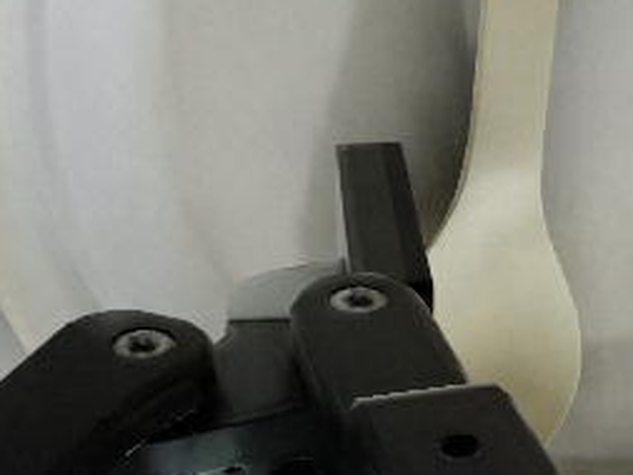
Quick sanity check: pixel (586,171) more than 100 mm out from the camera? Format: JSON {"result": true}
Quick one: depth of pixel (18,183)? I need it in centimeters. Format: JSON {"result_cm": 22.6}
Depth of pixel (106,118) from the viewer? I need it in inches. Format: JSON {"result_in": 9.1}
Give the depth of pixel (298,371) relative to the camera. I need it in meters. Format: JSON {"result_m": 0.127}
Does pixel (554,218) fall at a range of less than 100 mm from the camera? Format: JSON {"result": false}
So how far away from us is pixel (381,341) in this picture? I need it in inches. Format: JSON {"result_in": 4.7}
